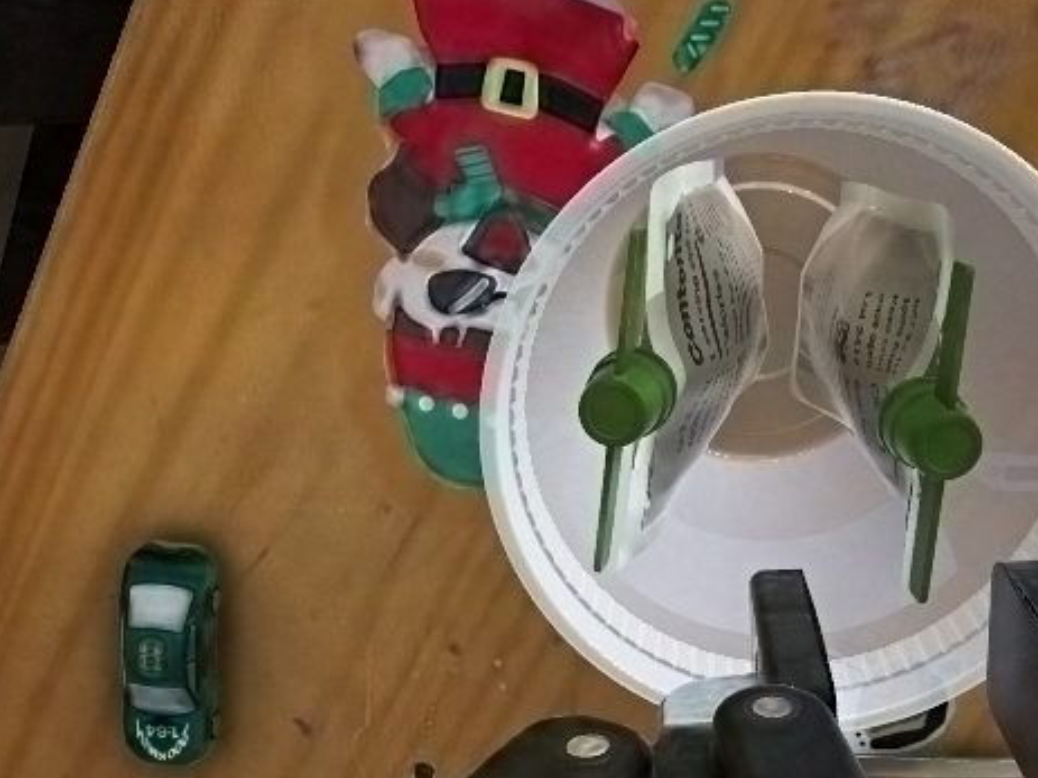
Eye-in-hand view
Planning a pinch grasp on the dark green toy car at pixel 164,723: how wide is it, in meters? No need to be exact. Close to 0.03 m.
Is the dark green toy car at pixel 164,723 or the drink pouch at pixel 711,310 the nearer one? The drink pouch.
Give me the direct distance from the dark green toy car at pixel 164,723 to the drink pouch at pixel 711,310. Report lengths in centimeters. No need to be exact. Approximately 22 cm.
